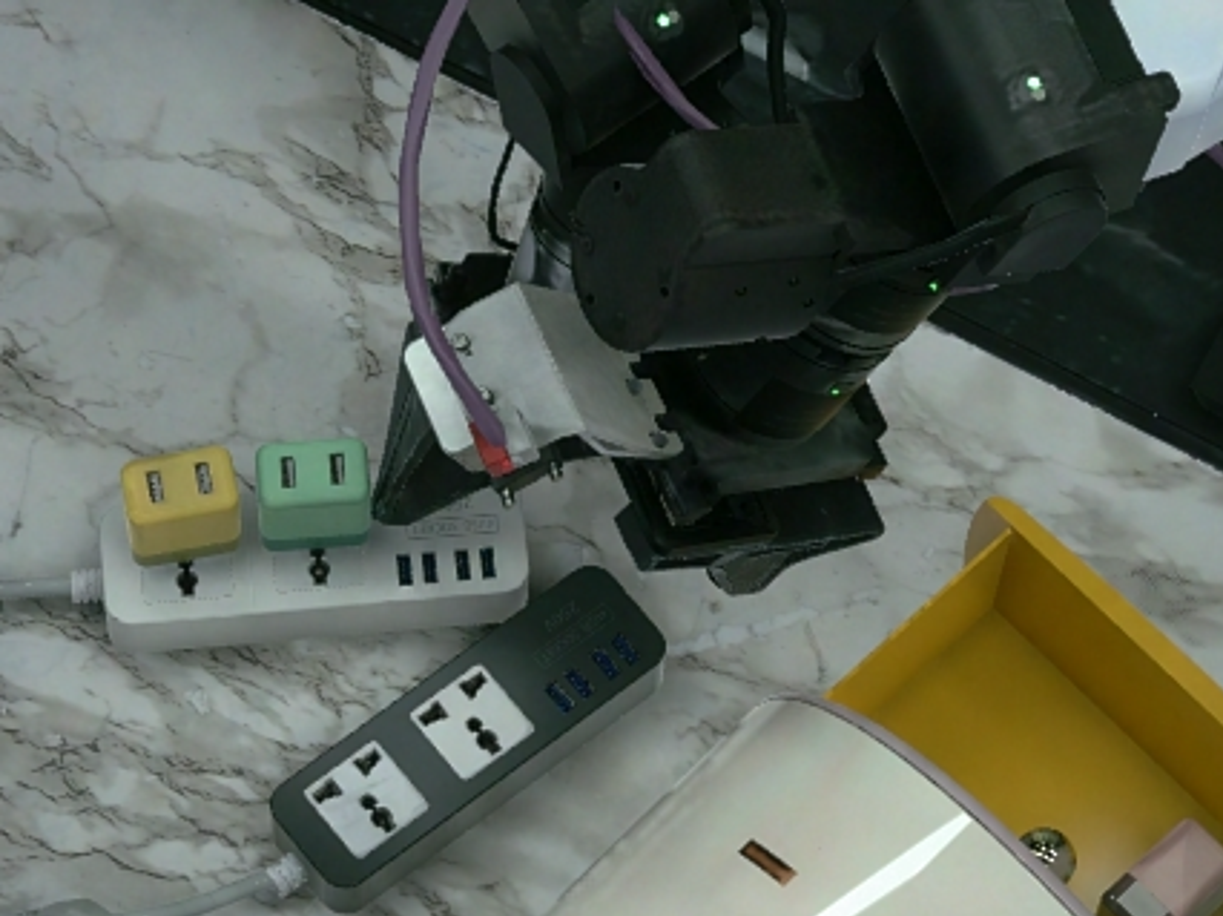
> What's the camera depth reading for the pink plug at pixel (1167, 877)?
1.99 m.
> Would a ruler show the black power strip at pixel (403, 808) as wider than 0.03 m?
Yes.
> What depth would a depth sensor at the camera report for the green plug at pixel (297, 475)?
2.09 m.
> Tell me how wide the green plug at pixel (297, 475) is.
0.04 m.
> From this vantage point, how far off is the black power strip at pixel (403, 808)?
2.10 m.
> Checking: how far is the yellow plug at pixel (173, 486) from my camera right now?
2.09 m.
